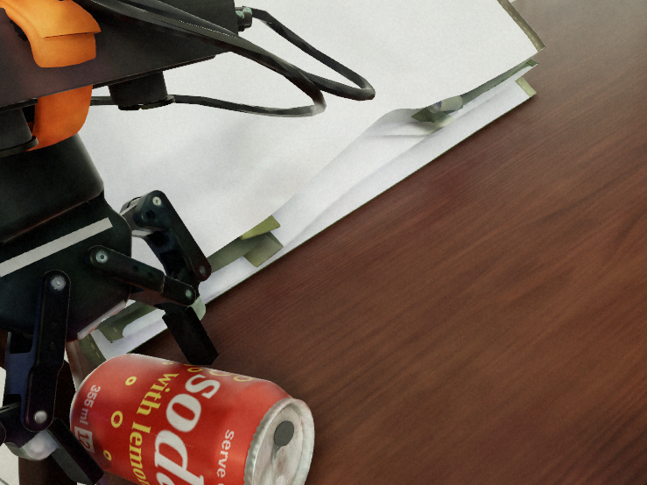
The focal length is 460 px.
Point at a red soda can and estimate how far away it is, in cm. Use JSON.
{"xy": [157, 439], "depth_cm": 20.8}
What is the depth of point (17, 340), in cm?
21.4
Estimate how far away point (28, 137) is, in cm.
13.7
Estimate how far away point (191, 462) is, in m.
0.197
